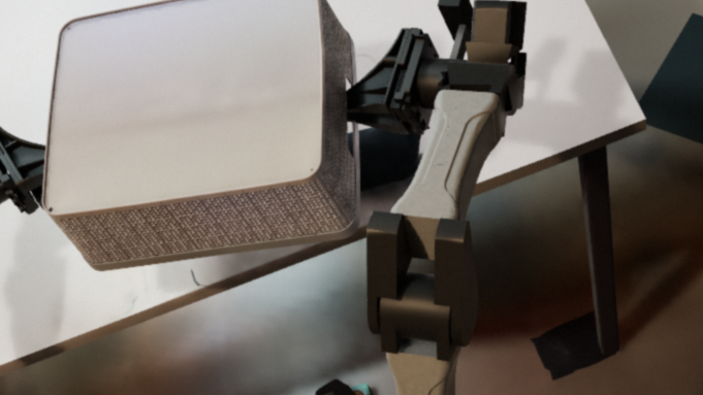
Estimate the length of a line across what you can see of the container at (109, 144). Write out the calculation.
Real size ≈ 33.7 cm
Edge pixels: (45, 144), (346, 104)
Size in the image = √((346 − 45)² + (144 − 104)²) = 304 px
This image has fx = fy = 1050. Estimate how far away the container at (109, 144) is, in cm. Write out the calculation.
Distance from the camera = focal length × real size ÷ size in the image = 1050 × 33.7 ÷ 304 = 116.4 cm
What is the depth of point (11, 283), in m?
1.44
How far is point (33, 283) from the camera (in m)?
1.43
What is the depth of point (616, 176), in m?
2.16
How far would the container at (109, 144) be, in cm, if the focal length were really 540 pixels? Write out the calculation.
Distance from the camera = focal length × real size ÷ size in the image = 540 × 33.7 ÷ 304 = 59.9 cm
